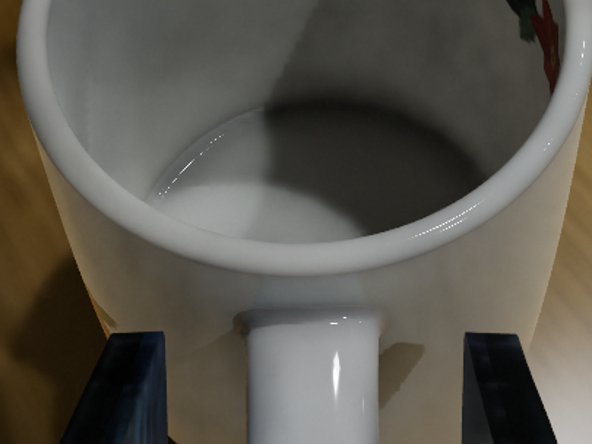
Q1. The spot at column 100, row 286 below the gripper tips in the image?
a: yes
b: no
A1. b

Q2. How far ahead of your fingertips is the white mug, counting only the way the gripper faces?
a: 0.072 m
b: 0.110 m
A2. b

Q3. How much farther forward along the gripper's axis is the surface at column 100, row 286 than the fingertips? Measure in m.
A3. 0.025 m.

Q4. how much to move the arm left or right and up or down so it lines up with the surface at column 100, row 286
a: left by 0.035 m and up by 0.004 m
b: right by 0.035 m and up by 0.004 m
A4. a

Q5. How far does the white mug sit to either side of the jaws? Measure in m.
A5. Right by 0.013 m.

